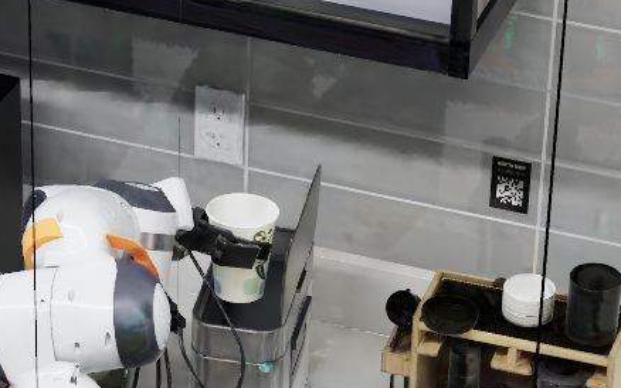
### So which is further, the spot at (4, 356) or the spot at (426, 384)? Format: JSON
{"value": "spot at (426, 384)"}

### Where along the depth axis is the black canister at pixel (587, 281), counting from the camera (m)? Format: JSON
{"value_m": 3.93}

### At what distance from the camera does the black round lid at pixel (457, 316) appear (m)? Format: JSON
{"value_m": 3.95}

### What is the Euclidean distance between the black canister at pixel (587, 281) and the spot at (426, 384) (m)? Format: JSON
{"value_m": 0.27}

